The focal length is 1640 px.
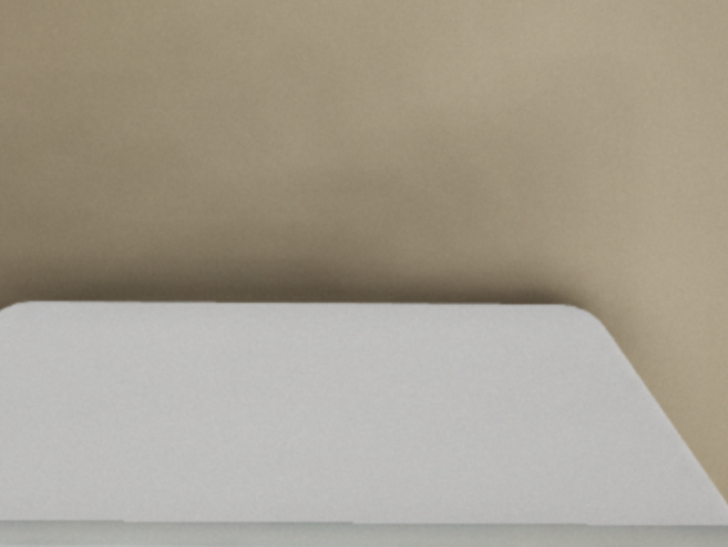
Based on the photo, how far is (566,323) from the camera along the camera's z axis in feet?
0.747

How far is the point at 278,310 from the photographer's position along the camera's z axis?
233 millimetres

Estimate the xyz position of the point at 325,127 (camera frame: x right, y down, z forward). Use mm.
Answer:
(-6, -21, 235)

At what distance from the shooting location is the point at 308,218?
23.9cm

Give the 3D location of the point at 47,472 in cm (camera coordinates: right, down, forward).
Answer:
(-3.3, 2.1, 17.2)

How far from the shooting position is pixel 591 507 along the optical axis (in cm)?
16.4

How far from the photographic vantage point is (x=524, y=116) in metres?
0.235

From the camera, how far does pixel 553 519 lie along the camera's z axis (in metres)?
0.161

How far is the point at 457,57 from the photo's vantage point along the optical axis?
233mm

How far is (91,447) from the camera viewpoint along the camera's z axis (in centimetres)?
17.9

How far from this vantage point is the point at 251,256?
0.788 feet
